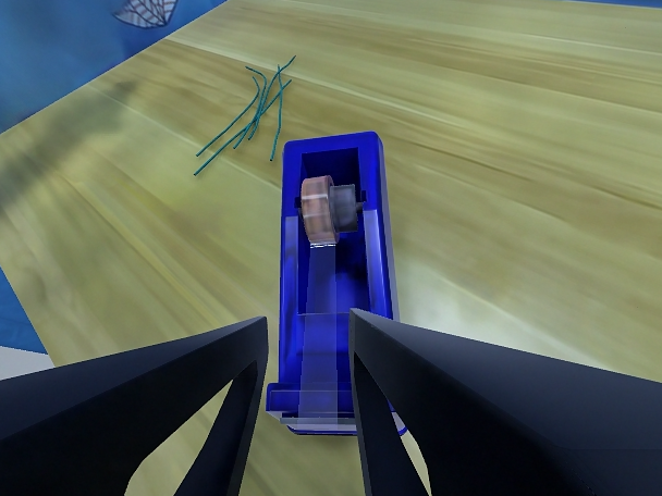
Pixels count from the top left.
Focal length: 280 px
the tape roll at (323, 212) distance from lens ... 12.8 centimetres
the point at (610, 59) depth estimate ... 26.3 centimetres
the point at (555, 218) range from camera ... 18.8 centimetres
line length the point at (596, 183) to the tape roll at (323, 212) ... 20.2 centimetres
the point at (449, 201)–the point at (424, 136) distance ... 7.4 centimetres
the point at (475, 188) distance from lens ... 20.9 centimetres
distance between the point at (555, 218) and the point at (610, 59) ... 20.6 centimetres
